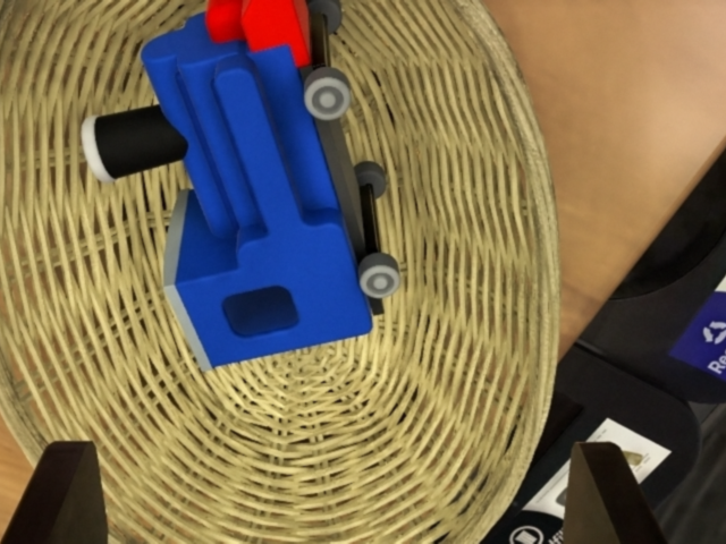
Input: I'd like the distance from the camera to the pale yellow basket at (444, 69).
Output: approx. 26.5 centimetres
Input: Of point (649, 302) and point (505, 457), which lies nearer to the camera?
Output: point (505, 457)
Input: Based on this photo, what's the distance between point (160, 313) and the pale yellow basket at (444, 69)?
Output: approx. 12.7 centimetres
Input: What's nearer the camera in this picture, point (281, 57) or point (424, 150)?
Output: point (281, 57)
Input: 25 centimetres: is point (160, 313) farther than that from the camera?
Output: yes
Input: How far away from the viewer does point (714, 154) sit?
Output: approx. 31.2 centimetres
